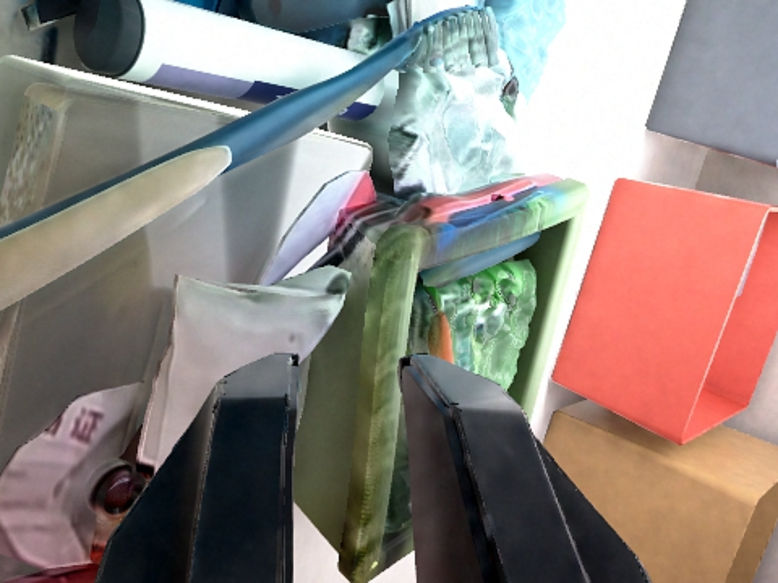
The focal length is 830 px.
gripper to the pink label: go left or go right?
left
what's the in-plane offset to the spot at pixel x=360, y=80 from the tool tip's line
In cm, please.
right: 0.6 cm / up: 1.2 cm
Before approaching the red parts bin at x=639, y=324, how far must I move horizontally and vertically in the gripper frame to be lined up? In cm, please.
right: 16.1 cm / down: 14.9 cm
